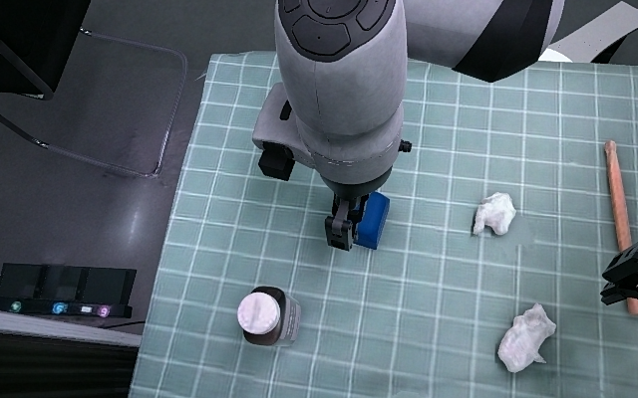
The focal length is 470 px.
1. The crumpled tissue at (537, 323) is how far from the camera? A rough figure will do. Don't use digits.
Twenty-one inches
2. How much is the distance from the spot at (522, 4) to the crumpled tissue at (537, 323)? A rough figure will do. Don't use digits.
Fifteen inches
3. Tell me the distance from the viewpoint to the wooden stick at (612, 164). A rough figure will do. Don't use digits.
Twenty-four inches
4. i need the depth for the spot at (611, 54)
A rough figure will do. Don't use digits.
Fifty-six inches
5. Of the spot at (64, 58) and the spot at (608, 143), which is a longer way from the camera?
The spot at (64, 58)
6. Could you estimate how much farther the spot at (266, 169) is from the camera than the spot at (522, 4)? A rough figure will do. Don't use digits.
Six inches
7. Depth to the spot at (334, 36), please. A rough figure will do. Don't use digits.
Ten inches
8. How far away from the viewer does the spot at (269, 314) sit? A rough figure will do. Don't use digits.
Eighteen inches
